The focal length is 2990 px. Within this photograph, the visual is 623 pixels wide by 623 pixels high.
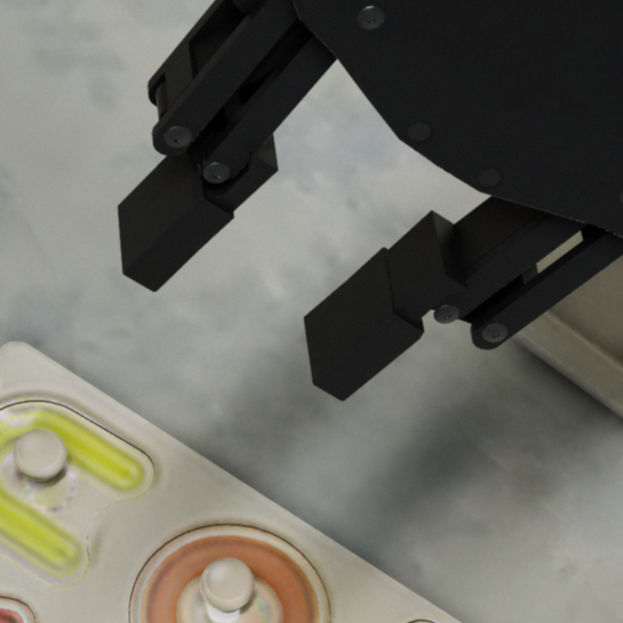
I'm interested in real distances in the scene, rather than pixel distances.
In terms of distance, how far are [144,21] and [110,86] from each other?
0.021m

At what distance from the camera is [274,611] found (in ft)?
2.283

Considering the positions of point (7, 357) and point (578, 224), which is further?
point (7, 357)

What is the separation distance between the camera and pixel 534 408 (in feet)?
2.384

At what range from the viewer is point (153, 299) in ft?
2.420

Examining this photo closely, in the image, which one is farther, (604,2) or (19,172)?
(19,172)

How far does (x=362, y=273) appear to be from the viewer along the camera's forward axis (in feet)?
1.746

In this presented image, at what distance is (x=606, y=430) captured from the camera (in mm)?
725

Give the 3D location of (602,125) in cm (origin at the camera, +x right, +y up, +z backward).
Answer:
(4.8, 3.0, -48.9)

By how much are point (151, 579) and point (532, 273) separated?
0.199 metres

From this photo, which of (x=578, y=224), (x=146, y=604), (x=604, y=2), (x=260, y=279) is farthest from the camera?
(x=260, y=279)

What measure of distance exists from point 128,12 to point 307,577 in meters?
0.164

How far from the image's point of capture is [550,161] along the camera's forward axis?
0.494 metres

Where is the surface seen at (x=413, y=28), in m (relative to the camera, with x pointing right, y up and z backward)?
(0.016, 0.045, -0.472)

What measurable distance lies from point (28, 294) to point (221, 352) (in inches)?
1.98

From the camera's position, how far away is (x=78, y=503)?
707 millimetres

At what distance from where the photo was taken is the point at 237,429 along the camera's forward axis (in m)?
0.723
